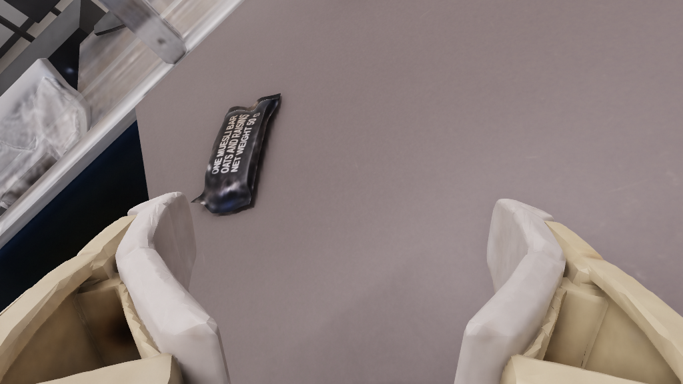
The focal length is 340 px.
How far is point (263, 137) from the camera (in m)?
0.30
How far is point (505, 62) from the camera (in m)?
0.22
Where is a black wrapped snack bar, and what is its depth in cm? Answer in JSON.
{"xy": [224, 167], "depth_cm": 29.5}
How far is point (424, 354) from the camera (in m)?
0.17
